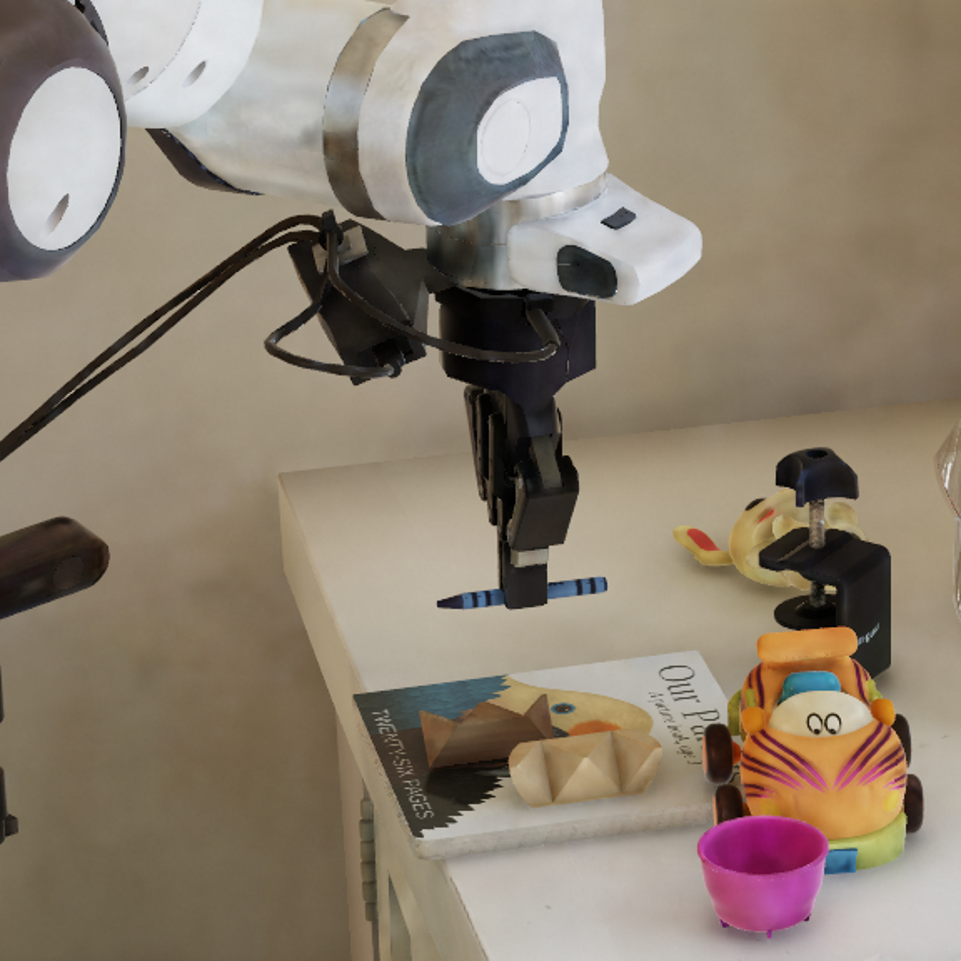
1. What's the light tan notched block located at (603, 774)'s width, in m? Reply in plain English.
Close to 0.03 meters.
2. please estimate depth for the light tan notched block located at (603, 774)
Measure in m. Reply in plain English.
I'd estimate 2.14 meters.
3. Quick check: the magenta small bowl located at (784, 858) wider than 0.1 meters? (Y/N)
N
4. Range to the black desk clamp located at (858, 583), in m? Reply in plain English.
2.25 meters or so.
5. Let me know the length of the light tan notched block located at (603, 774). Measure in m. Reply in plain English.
It's about 0.07 meters long.
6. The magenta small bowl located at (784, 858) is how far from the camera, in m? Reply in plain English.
Depth: 2.07 meters.
